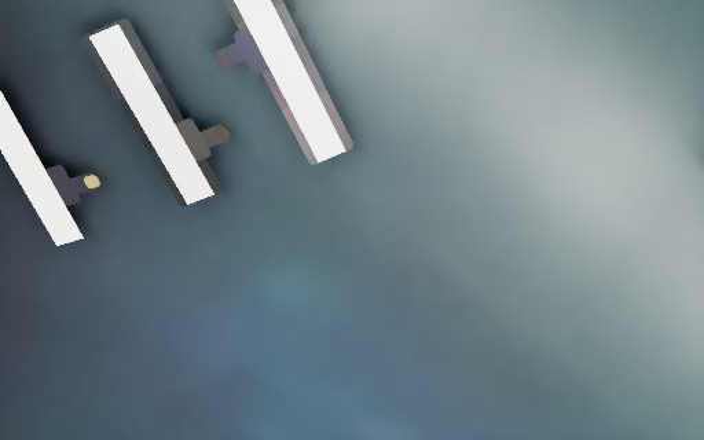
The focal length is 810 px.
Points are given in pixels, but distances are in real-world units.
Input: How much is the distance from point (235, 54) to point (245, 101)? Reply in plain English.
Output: They're about 0.013 meters apart.
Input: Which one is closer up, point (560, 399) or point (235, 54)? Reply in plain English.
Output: I'd say point (235, 54).
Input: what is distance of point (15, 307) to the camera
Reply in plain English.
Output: The camera is 0.210 meters from point (15, 307).
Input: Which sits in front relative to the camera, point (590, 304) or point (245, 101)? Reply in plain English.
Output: Point (245, 101) is the nearer one.
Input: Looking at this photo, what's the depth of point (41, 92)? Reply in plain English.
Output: Close to 0.181 meters.
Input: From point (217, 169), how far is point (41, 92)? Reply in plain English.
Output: Looks like 0.042 meters.
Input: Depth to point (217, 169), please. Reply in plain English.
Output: Close to 0.193 meters.
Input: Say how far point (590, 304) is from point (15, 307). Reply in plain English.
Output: Roughly 0.152 meters in a straight line.
